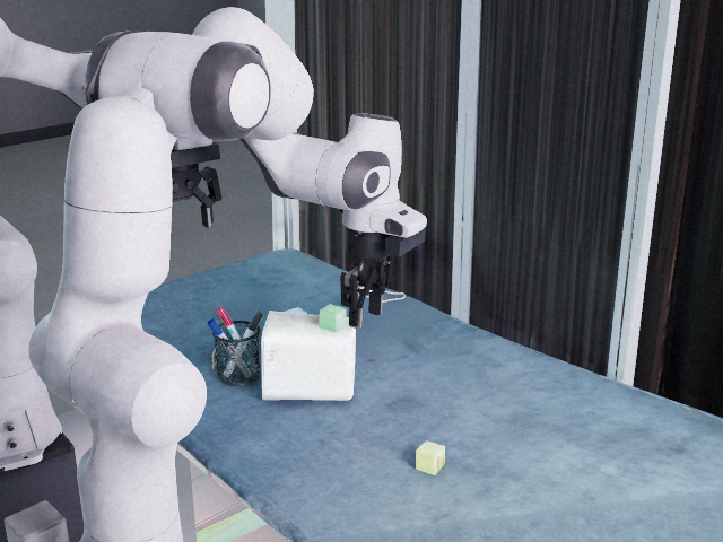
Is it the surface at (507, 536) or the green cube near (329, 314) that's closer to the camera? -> Pretty sure it's the surface at (507, 536).
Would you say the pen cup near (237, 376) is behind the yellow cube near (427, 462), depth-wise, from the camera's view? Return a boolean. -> True
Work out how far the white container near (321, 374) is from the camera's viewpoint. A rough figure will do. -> 5 ft or so.
